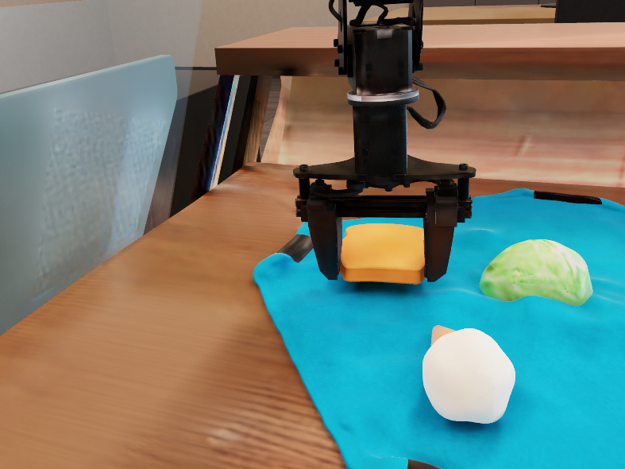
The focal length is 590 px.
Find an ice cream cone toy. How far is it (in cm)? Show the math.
Location: (461, 364)
Opposite edges: (422, 370), (515, 379)
Span in the image = sqrt((515 - 422)^2 + (379 - 370)^2) = 93 px
Physical span ≈ 3.8 cm
Depth = focal length * physical span / span in the image = 590 * 3.8 / 93 = 24.1 cm
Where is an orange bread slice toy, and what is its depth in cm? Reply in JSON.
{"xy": [364, 247], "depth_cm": 36.9}
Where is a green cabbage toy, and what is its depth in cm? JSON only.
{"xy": [548, 277], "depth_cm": 32.5}
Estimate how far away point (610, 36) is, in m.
0.498
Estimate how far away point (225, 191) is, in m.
0.548
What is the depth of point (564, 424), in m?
0.248
